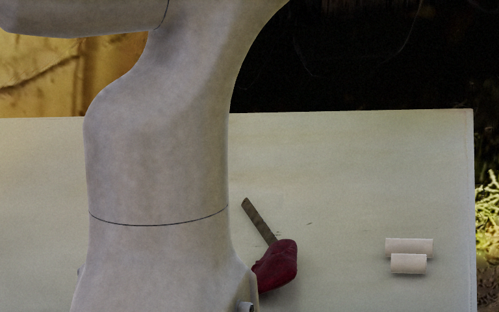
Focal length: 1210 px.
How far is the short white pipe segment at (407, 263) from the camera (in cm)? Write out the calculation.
Real span ≈ 3.4 cm
Edge pixels: (390, 263), (426, 263)
Apparent span = 426 − 390 = 36 px
Depth = focal length × real span / apparent span = 1210 × 3.4 / 36 = 114.3 cm
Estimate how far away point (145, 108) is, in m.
0.876
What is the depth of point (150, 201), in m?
0.887
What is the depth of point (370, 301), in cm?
112.4
